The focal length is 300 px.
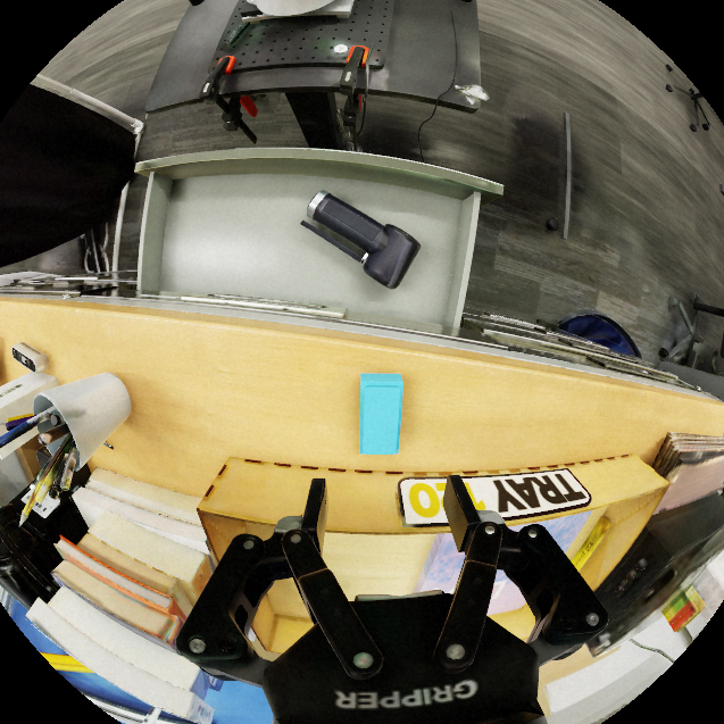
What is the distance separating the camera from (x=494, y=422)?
9.87 inches

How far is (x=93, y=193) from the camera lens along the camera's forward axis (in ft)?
2.740

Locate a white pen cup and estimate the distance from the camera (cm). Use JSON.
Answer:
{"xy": [94, 409], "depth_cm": 18.7}

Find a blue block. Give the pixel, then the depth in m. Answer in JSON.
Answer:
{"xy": [373, 437], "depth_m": 0.226}

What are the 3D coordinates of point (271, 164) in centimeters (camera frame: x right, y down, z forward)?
(-13.0, -28.3, 34.9)

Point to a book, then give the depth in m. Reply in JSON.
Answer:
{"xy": [150, 502], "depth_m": 0.258}

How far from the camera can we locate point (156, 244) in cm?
40.5

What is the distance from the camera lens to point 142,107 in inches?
32.88

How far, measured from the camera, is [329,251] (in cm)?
43.7

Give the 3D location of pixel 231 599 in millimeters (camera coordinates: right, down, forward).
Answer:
(-43, 79, 71)

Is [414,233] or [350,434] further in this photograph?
[414,233]

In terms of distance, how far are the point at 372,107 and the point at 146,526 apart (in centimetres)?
143.5

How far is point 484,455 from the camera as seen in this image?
0.261m

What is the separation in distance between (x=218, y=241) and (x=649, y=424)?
70.0cm

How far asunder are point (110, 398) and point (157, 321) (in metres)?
0.091

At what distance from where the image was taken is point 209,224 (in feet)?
1.375

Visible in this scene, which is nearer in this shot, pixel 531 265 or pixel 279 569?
pixel 279 569

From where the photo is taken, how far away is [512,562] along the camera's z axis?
95mm

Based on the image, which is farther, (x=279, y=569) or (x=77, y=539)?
(x=77, y=539)

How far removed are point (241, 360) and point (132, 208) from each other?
147.9 centimetres
